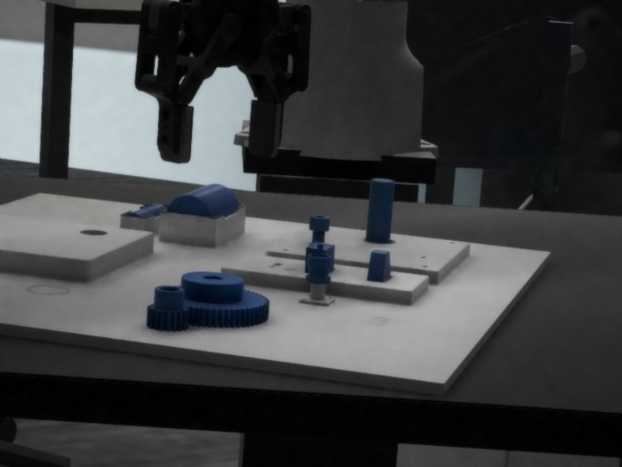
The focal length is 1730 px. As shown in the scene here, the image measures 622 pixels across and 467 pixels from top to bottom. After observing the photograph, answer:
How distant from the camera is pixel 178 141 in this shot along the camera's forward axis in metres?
1.12

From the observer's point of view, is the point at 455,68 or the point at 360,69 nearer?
the point at 360,69

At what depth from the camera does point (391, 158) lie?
153.3cm

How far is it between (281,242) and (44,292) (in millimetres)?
239

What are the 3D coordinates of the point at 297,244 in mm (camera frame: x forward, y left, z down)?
(1117, 9, 7)

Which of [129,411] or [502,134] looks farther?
[502,134]

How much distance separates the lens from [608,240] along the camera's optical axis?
4.276 ft

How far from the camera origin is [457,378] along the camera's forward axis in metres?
0.87

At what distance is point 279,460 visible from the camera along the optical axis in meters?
1.57

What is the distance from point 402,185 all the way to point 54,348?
2.267 feet

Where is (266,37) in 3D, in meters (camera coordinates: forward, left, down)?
(1.146, 0.029, -0.129)

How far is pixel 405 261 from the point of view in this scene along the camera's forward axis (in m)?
1.09

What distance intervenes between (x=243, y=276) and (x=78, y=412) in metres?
0.21

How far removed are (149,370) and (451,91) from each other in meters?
1.46

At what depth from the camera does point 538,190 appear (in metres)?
2.15

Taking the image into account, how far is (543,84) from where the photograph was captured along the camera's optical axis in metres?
2.13

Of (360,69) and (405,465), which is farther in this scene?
(405,465)
